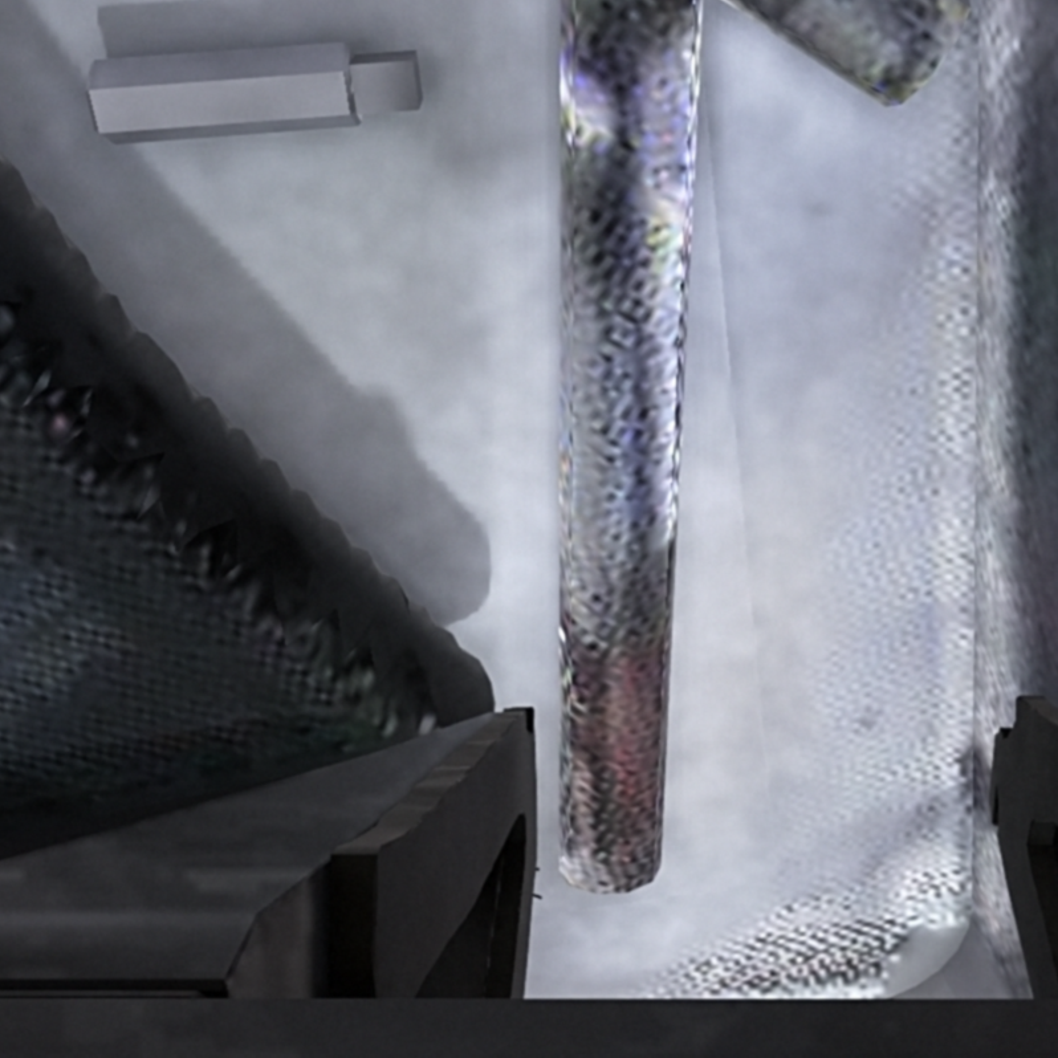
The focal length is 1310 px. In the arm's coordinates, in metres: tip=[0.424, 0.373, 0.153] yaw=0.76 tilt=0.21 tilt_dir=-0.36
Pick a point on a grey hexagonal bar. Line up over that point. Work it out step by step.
Grey hexagonal bar: at (293, 81)
Going straight down, the gripper lands at: (685, 418)
Error right in the picture ≈ -0.052 m
Error up in the picture ≈ 0.056 m
Picture right, in the arm's axes = (cos(yaw), sin(yaw)) = (cos(0.76), sin(0.76)) = (0.725, 0.689)
Picture up, in the arm's axes = (-sin(yaw), cos(yaw)) = (-0.689, 0.725)
Move = error right × picture right + error up × picture up = -0.052 × (0.725, 0.689) + 0.056 × (-0.689, 0.725) = (-0.076, 0.005) m
Goal = tip + move = (0.424, 0.373) + (-0.076, 0.005) = (0.348, 0.378) m
Distance to move = √((-0.076)² + 0.005²) = 0.076 m
Lined up already (within 0.02 m)? 0.076 ≥ 0.02, so no
